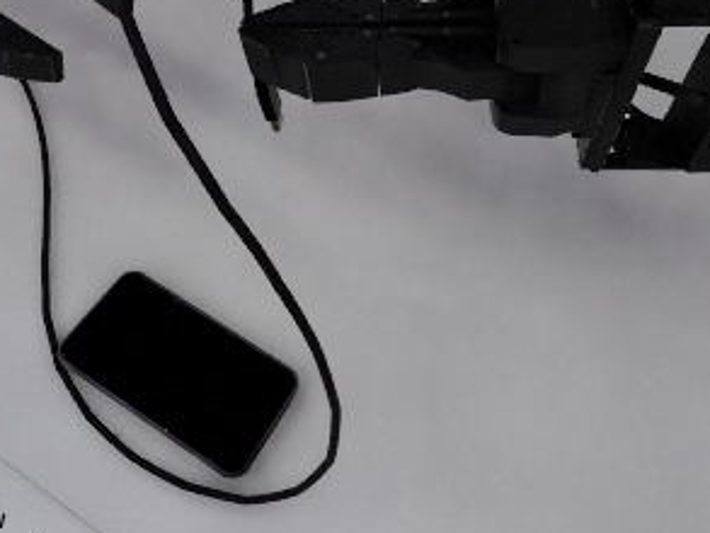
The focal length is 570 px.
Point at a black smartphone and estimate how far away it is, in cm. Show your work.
Location: (248, 393)
Edge pixels: (89, 310), (273, 433)
Size in pixels = sqrt((273 - 89)^2 + (433 - 310)^2) = 221 px
Actual size: about 15.3 cm
Depth = focal length * actual size / size in pixels = 570 * 15.3 / 221 = 39.5 cm
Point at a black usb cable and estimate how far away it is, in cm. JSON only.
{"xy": [241, 226], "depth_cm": 22.3}
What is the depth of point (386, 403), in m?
0.401
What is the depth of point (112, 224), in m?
0.443
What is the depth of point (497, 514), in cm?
37.4
